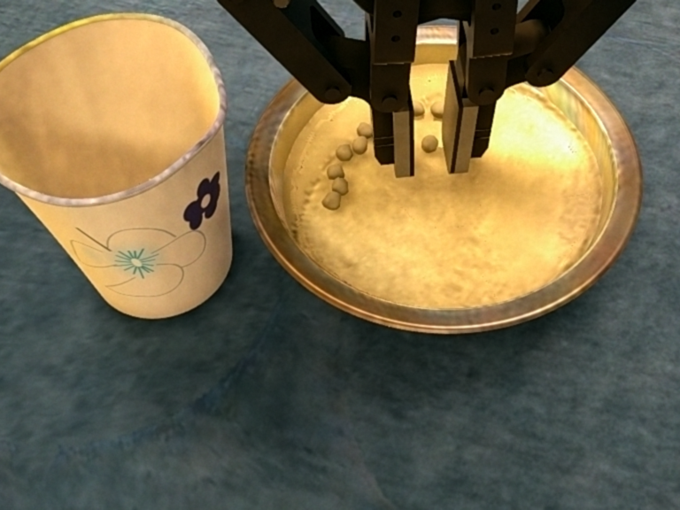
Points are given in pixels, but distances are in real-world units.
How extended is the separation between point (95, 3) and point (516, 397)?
27.2 centimetres

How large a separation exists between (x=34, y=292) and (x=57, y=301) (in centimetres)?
1.1

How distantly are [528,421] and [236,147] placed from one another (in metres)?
0.162

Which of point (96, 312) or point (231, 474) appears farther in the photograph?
point (96, 312)

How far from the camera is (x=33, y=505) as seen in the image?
0.936 ft

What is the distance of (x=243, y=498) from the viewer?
28.2 cm

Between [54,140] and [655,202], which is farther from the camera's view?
[655,202]

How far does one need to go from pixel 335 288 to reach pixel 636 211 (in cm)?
10.3

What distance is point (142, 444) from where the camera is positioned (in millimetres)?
295

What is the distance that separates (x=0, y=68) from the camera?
0.906ft

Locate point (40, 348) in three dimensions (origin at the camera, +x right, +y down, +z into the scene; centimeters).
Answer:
(-10.7, 3.3, 31.7)

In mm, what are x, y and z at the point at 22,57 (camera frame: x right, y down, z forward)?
(-100, -62, 281)

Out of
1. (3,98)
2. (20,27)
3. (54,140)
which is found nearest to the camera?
(3,98)

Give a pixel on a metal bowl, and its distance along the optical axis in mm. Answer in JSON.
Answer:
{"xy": [610, 142], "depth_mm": 307}

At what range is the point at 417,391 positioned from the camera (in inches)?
11.79

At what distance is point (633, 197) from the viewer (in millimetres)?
292

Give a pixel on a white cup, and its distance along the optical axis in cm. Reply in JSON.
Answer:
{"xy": [150, 98], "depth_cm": 31.0}

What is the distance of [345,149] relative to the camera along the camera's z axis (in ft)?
1.079

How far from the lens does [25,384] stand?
1.016 feet
